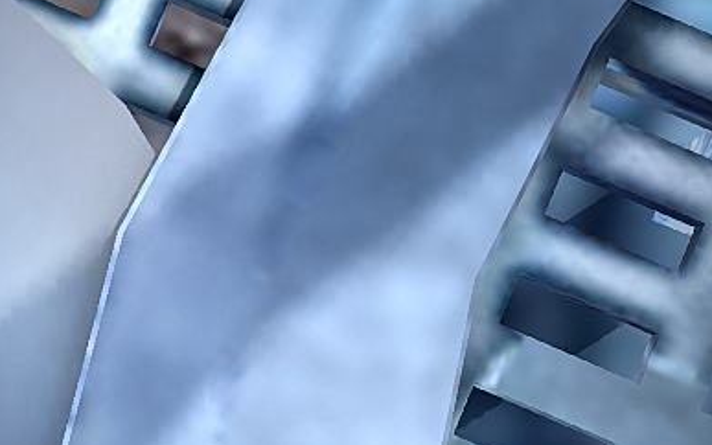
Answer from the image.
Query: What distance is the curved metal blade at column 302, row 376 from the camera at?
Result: ~262 mm
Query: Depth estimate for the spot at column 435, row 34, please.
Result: ~271 mm
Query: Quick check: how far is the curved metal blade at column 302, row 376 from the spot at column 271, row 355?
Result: ~6 mm
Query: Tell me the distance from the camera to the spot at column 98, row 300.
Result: ~264 mm
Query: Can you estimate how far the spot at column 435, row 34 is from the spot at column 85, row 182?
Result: ~62 mm
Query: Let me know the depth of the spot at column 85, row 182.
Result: ~266 mm
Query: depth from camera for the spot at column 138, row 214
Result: ~262 mm
